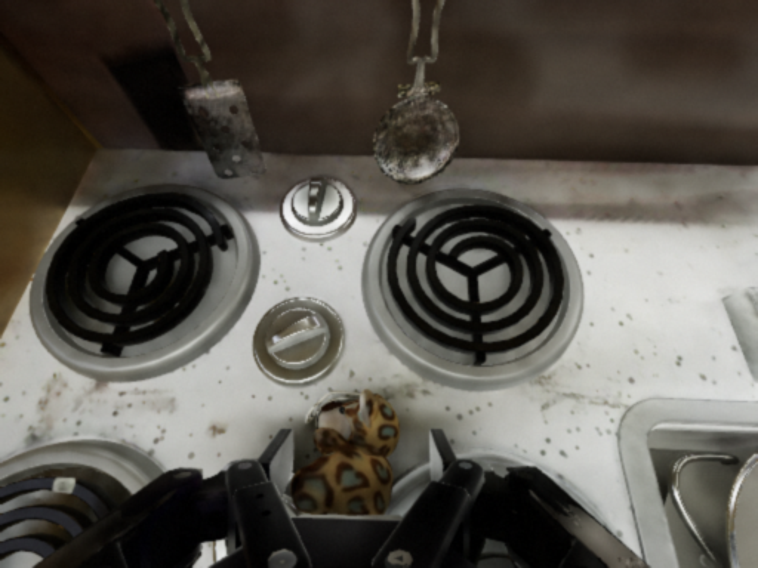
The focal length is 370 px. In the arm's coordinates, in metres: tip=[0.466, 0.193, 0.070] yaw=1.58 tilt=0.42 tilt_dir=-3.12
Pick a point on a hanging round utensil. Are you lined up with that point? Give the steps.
Hanging round utensil: at (431, 141)
Spot straight below the gripper: (362, 446)
Gap right in the image ≈ 0.036 m
Gap up in the image ≈ 0.145 m
Image right, in the arm's axes = (cos(yaw), sin(yaw)) = (cos(1.58), sin(1.58)) = (-0.009, 1.000)
Image up, in the arm's axes = (-sin(yaw), cos(yaw)) = (-1.000, -0.009)
Move = gap right × image right + gap up × image up = 0.036 × (-0.009, 1.000) + 0.145 × (-1.000, -0.009) = (-0.145, 0.035) m
Target = tip + move = (0.466, 0.193) + (-0.145, 0.035) = (0.321, 0.228) m
Distance to move = √((-0.145)² + 0.035²) = 0.149 m
Lined up (within 0.02 m)? 0.149 ≥ 0.02, so no
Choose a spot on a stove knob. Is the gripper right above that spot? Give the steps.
Stove knob: at (310, 201)
Spot straight below the gripper: (362, 446)
Gap right in the image ≈ -0.036 m
Gap up in the image ≈ 0.143 m
Image right, in the arm's axes = (cos(yaw), sin(yaw)) = (cos(1.58), sin(1.58)) = (-0.009, 1.000)
Image up, in the arm's axes = (-sin(yaw), cos(yaw)) = (-1.000, -0.009)
Move = gap right × image right + gap up × image up = -0.036 × (-0.009, 1.000) + 0.143 × (-1.000, -0.009) = (-0.143, -0.037) m
Target = tip + move = (0.466, 0.193) + (-0.143, -0.037) = (0.323, 0.156) m
Distance to move = √((-0.143)² + (-0.037)²) = 0.148 m
Lined up (within 0.02 m)? 0.148 ≥ 0.02, so no
